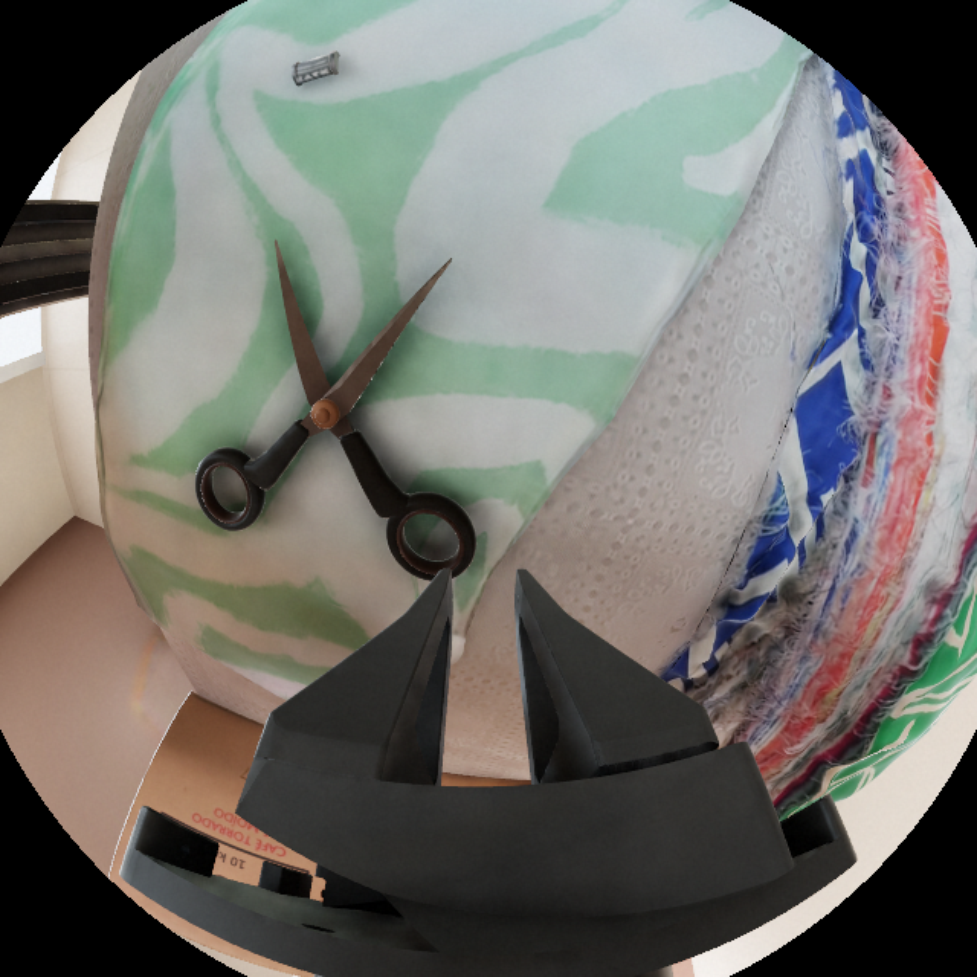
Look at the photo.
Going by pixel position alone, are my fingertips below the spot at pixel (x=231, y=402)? Yes.
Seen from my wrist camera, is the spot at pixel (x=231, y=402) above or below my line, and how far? You need 2.2 inches up.
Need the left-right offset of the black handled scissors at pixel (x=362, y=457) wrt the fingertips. Roughly 1.5 inches left.
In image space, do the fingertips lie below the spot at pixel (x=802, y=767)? No.
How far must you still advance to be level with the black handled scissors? 0.8 inches in the pointing direction.
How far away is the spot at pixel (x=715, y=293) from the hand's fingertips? Roughly 5.0 inches.
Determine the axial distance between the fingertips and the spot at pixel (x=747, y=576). I'd say 1.0 inches.
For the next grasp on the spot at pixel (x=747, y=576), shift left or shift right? Right, judging by the image.
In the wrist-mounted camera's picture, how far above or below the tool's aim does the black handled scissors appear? It's 1.4 inches up.
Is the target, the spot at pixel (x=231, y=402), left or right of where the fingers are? Should be left.
